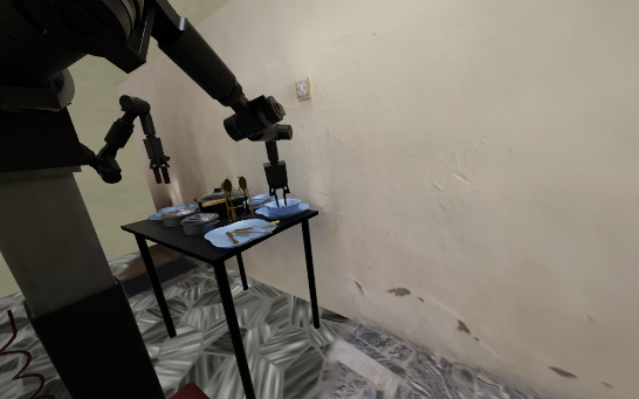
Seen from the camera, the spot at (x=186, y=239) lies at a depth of ninety-five centimetres.
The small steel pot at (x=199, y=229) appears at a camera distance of ninety-seven centimetres.
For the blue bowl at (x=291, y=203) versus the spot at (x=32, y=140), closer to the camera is the spot at (x=32, y=140).
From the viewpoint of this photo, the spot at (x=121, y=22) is twenty-eight centimetres away.
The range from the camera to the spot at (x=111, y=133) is one hundred three centimetres.
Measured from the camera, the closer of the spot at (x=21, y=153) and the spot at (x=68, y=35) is the spot at (x=68, y=35).
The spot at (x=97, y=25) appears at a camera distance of twenty-eight centimetres.
